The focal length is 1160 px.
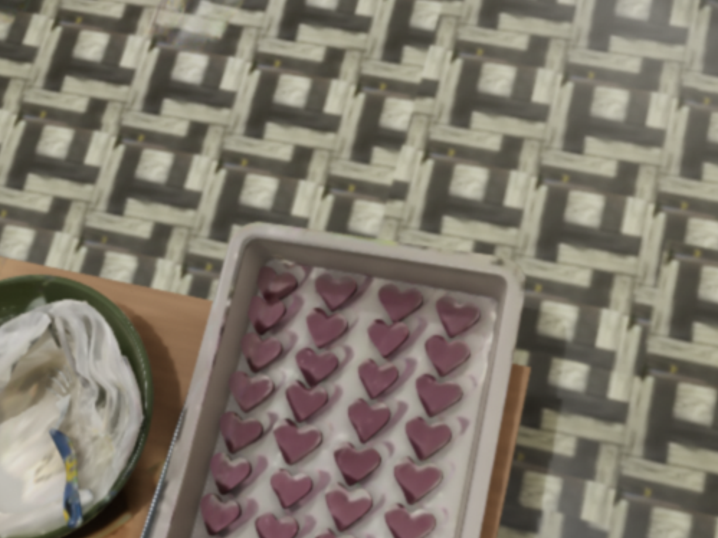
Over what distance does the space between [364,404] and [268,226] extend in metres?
0.21

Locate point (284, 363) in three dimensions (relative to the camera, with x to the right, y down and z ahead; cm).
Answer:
(-7.7, 9.8, 121.4)

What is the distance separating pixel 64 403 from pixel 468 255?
1.481ft

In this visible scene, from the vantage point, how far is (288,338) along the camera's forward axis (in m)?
1.22

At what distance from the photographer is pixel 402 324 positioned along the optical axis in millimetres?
1195

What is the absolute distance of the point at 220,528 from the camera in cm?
116.8

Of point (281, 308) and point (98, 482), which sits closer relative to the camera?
point (98, 482)

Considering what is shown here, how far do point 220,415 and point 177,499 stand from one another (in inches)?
3.92

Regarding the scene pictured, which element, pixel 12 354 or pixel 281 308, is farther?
pixel 281 308

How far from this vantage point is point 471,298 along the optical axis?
3.941ft

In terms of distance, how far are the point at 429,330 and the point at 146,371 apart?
288mm

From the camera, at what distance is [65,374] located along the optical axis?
1265 millimetres

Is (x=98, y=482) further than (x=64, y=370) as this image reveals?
No

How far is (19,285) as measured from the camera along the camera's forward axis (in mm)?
1206

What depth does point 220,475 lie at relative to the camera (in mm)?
1182

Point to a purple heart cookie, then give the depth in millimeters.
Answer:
(213, 508), 1174 millimeters

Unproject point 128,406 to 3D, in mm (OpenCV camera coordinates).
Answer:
(-223, 133, 1142)

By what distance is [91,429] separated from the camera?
3.870ft
